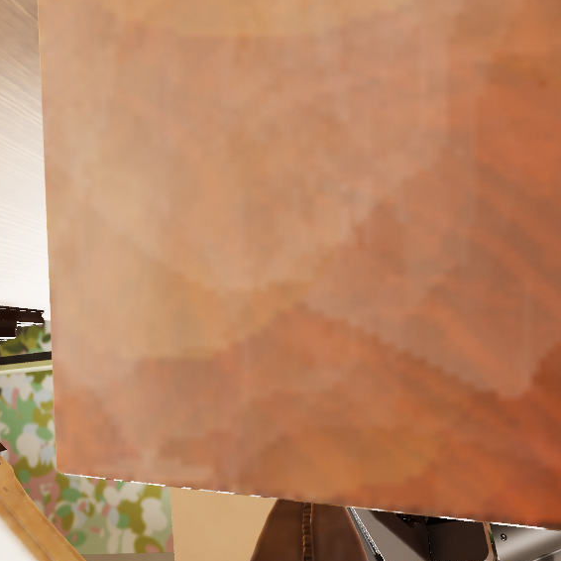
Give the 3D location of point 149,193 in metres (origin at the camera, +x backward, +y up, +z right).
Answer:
(-0.043, 0.007, -0.010)

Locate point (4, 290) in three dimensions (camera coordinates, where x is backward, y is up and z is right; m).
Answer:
(-0.490, -0.009, -0.243)

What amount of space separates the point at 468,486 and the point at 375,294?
1.0 centimetres

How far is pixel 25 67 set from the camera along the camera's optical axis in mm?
152

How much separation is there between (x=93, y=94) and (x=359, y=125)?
0.029 metres

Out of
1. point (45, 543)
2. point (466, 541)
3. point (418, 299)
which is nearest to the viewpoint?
point (418, 299)

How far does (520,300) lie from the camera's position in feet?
0.080

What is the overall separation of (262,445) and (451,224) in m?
0.017

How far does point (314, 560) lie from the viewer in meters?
0.066

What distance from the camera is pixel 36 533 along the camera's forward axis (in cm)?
43.9

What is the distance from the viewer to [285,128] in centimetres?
3.4

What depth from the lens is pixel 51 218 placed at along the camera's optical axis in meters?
0.053

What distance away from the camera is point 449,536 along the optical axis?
267mm

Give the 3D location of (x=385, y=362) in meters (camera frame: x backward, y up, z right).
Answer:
(-0.029, -0.004, 0.005)

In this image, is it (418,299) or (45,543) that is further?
(45,543)

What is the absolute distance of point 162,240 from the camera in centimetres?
4.2

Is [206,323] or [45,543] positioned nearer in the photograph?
[206,323]

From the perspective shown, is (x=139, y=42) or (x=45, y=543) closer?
(x=139, y=42)

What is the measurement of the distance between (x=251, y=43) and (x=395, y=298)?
0.020 meters

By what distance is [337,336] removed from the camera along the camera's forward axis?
0.100ft

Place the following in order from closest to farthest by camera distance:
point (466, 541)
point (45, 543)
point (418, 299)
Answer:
point (418, 299) → point (466, 541) → point (45, 543)
